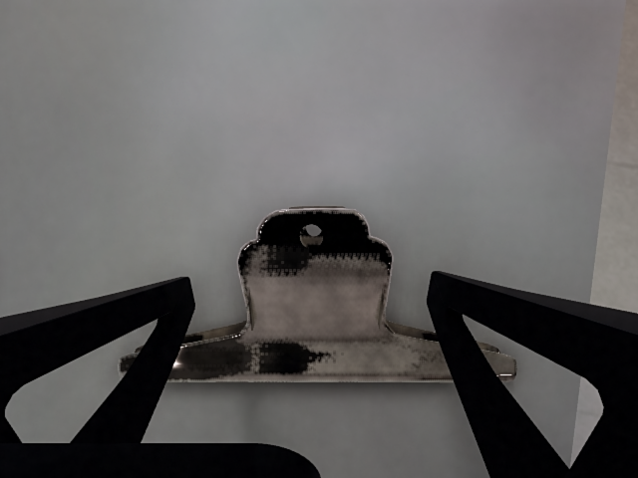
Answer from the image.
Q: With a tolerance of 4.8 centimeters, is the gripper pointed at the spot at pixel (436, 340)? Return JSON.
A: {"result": false}
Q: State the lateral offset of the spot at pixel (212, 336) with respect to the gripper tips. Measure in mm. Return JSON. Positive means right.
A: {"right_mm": -48}
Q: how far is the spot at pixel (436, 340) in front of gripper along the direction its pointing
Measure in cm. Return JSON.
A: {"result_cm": 1.5}
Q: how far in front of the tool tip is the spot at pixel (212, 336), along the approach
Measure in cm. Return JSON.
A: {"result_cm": 1.6}
